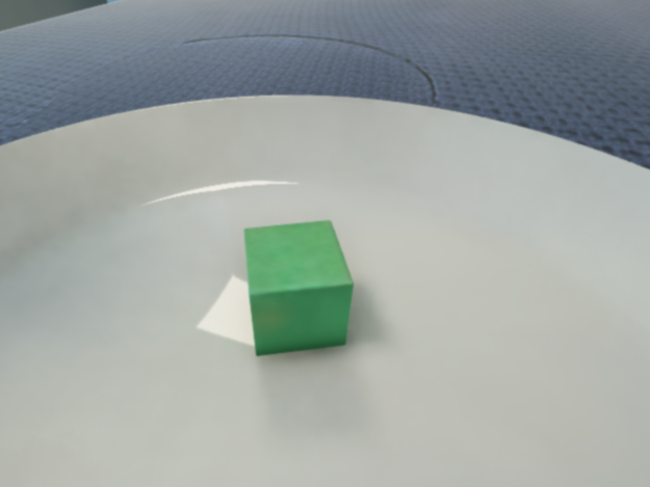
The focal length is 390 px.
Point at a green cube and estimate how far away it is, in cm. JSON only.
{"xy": [301, 319], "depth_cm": 7.8}
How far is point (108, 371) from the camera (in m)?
0.083
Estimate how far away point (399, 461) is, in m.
0.068
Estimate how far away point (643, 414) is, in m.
0.075
